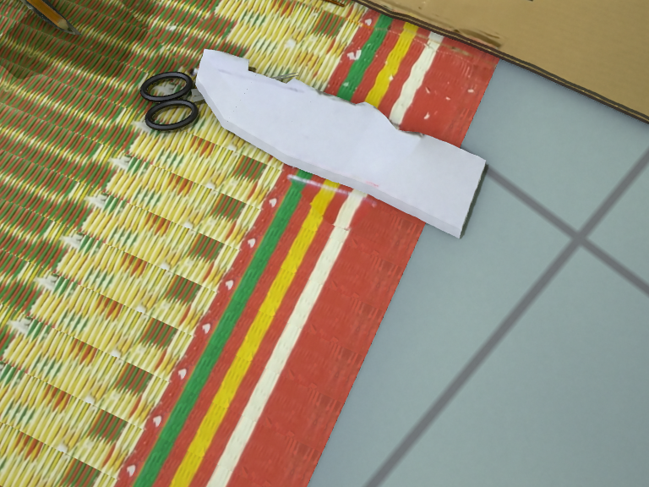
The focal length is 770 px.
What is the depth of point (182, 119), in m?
0.648
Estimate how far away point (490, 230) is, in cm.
60.7
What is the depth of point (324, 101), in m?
0.640
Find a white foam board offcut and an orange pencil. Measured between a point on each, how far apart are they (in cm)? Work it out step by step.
White foam board offcut: pixel (368, 147), depth ≈ 62.6 cm
Orange pencil: pixel (41, 8), depth ≈ 63.4 cm
Gap in the image plane ≈ 29.2 cm
Depth gap = 63.4 - 62.6 = 0.8 cm
Straight-line distance = √(gap in the image plane² + depth gap²) = √(29.2² + 0.8²) = 29.2 cm
